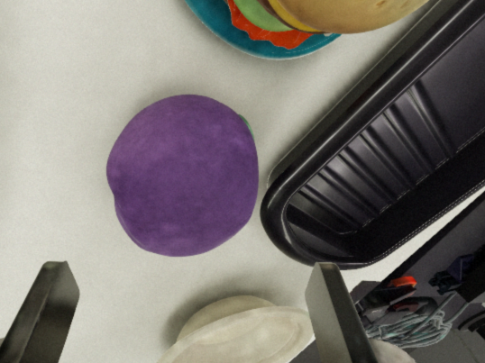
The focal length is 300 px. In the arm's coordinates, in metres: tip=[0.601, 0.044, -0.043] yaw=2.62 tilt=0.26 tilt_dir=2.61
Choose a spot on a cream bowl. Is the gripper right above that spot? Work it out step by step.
Cream bowl: pixel (241, 350)
Going straight down, the gripper lands at: (189, 236)
Error right in the image ≈ 0.061 m
Error up in the image ≈ -0.255 m
Image right, in the arm's axes = (cos(yaw), sin(yaw)) = (cos(2.62), sin(2.62)) = (-0.867, 0.498)
Image up, in the arm's axes = (-sin(yaw), cos(yaw)) = (-0.498, -0.867)
Move = error right · image right + error up · image up = 0.061 · (-0.867, 0.498) + (-0.255) · (-0.498, -0.867) = (0.074, 0.251) m
Goal = tip + move = (0.601, 0.044) + (0.074, 0.251) = (0.675, 0.295) m
Distance to move = √(0.074² + 0.251²) = 0.262 m
Lined up (within 0.02 m)? 0.262 ≥ 0.02, so no
